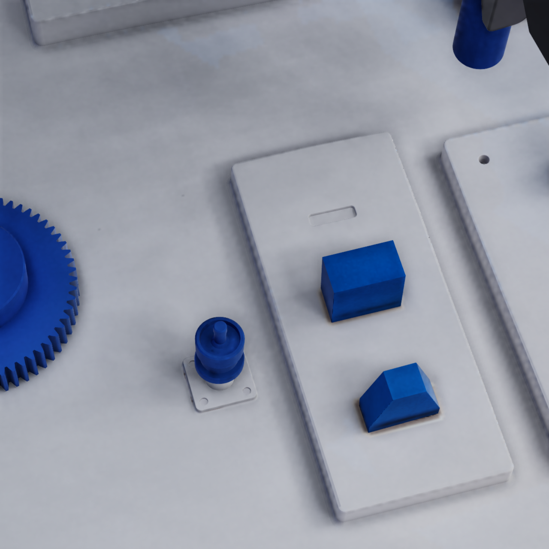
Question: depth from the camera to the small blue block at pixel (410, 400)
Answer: approx. 416 millimetres

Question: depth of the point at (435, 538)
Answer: approx. 421 millimetres

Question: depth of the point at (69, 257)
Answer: approx. 453 millimetres

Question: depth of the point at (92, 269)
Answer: approx. 460 millimetres

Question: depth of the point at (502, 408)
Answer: approx. 440 millimetres

